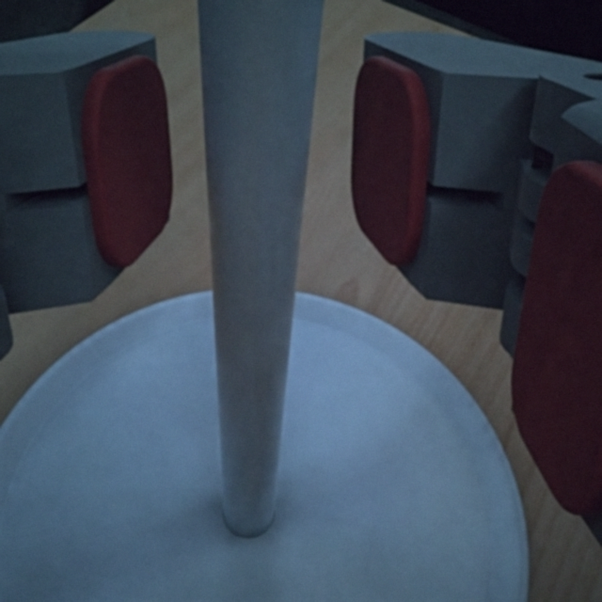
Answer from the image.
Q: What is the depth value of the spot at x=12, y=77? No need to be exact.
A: The camera is 9cm from the spot at x=12, y=77.
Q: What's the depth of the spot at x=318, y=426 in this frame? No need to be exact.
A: Roughly 29cm.
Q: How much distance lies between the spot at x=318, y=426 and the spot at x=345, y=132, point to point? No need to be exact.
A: 19cm
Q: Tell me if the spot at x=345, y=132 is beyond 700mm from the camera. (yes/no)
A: No.
